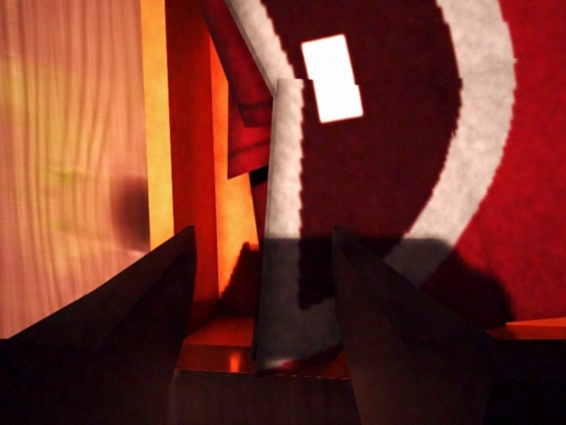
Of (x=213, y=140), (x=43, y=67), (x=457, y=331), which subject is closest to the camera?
(x=457, y=331)

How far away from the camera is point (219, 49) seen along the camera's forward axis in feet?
0.52

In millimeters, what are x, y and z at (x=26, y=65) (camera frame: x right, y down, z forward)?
(-102, -59, 216)

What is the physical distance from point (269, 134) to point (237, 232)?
4.6 cm

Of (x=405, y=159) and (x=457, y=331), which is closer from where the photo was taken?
(x=457, y=331)

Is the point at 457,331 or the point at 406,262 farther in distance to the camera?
the point at 406,262

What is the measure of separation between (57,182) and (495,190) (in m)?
0.16

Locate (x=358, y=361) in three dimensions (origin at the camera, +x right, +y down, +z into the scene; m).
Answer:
(0.015, 0.030, 0.108)

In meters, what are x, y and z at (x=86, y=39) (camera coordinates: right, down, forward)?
(-0.075, -0.067, 0.209)

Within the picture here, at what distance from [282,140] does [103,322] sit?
0.08 metres

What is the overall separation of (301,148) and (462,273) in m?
0.06

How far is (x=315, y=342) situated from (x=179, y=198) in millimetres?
59

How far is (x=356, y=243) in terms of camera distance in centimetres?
12.1

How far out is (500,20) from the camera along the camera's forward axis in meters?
0.14

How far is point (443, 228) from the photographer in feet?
0.50

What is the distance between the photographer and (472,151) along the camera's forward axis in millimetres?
151

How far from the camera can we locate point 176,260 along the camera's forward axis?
113 millimetres

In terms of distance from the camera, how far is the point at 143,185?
20.7 centimetres

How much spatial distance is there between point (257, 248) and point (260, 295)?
1.71 inches

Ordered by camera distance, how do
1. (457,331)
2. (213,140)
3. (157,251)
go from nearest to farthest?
(457,331)
(157,251)
(213,140)

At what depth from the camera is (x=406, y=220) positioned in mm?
151

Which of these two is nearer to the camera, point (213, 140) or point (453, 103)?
point (453, 103)

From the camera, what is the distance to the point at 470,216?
15.3 cm
